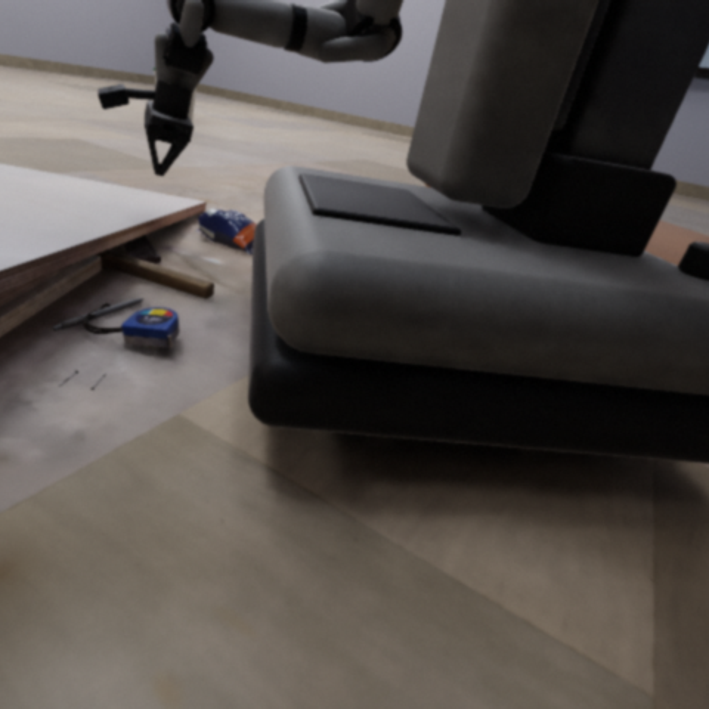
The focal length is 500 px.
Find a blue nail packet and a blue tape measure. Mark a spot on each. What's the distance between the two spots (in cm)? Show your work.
Blue nail packet: pixel (220, 231), depth ~ 98.7 cm
Blue tape measure: pixel (152, 331), depth ~ 58.3 cm
Gap across the image ~ 21.7 cm
Depth gap = 98.7 - 58.3 = 40.4 cm
Distance = sqrt(gap across the image**2 + depth gap**2) = sqrt(21.7**2 + 40.4**2) = 45.9 cm
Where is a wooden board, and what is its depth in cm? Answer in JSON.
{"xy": [14, 313], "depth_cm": 55.1}
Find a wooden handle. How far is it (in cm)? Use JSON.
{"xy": [204, 291], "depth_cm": 75.0}
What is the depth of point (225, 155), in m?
2.07
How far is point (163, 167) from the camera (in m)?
0.85
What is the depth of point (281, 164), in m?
2.10
